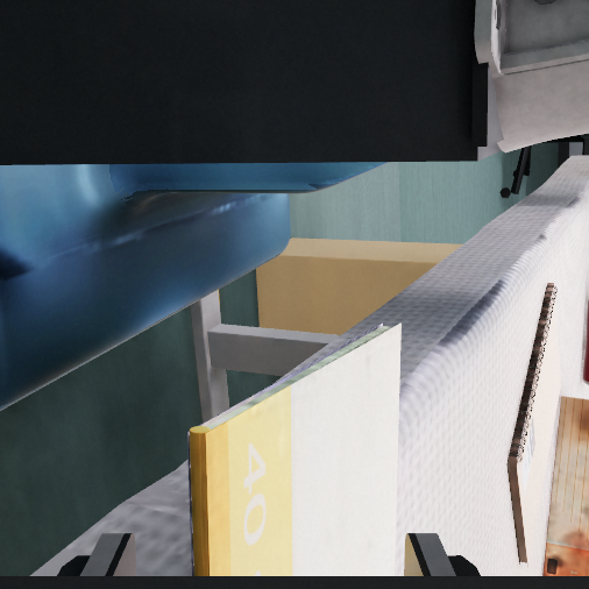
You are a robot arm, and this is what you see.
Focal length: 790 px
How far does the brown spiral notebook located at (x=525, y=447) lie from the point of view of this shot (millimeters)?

About 653 mm.

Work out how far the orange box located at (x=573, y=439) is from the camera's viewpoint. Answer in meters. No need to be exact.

The camera is 0.90 m from the orange box located at (x=573, y=439).

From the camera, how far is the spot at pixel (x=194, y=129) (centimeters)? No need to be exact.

Roughly 56 cm.

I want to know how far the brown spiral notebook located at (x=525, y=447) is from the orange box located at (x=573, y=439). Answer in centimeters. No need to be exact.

Around 28 cm, point to point.

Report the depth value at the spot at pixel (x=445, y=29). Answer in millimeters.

It's 466 mm away.

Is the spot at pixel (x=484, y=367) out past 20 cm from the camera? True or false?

True.

